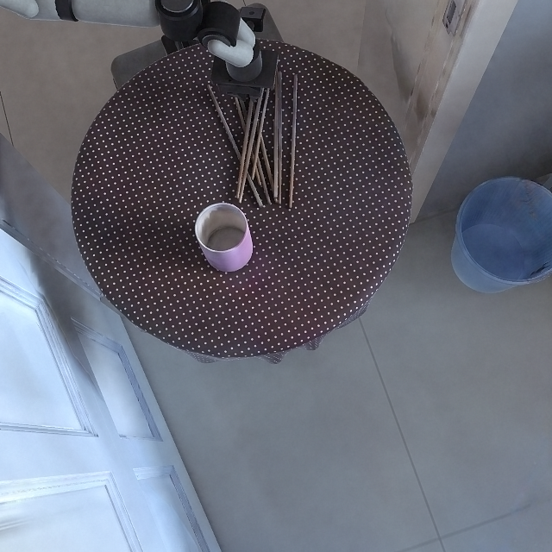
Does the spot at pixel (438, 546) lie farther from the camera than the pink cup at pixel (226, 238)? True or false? true
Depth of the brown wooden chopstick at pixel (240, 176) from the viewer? 1165 mm
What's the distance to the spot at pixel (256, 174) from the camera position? 1172 mm
